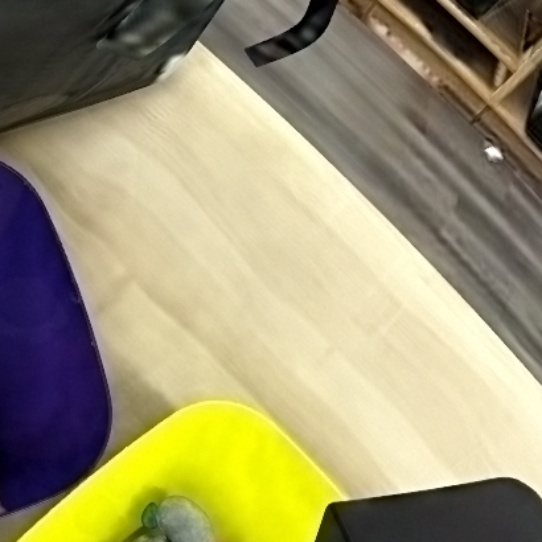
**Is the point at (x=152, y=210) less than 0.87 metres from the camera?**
Yes

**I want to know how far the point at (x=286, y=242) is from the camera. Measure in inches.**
It's about 20.8 inches away.

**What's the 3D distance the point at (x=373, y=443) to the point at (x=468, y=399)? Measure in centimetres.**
Approximately 11.9 centimetres.

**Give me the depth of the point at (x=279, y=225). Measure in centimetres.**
53.2 centimetres, roughly.

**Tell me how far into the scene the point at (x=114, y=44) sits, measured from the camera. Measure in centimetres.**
Roughly 31.6 centimetres.

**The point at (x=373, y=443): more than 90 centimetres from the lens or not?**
No

